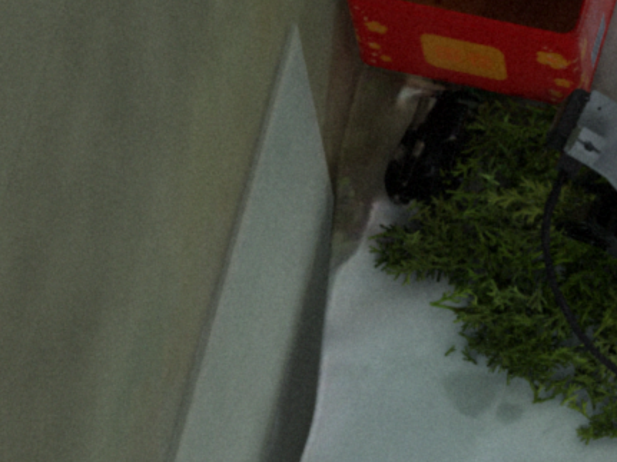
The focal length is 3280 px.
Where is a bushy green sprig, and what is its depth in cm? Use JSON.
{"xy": [454, 235], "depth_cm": 255.0}
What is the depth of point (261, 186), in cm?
236.6
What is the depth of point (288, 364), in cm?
254.3
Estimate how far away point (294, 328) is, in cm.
254.4
